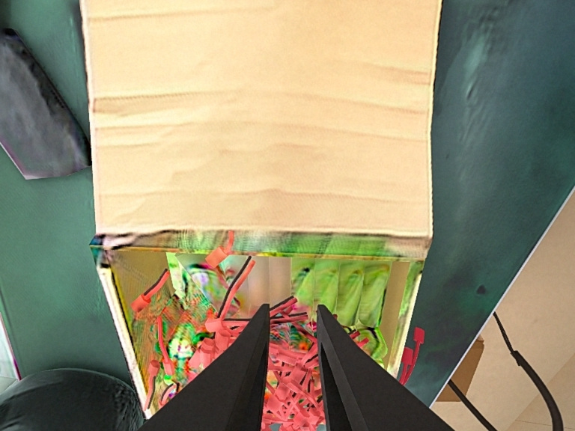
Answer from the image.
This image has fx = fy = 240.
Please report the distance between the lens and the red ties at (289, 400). 122 millimetres
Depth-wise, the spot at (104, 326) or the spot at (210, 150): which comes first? The spot at (210, 150)
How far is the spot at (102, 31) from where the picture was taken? 104 millimetres
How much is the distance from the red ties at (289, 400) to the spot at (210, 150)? 130 millimetres
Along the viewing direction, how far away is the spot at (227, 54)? 106 millimetres
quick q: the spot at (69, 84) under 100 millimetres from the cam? Nope
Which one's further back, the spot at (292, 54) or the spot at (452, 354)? The spot at (452, 354)
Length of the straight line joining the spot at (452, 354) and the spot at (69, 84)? 342 millimetres
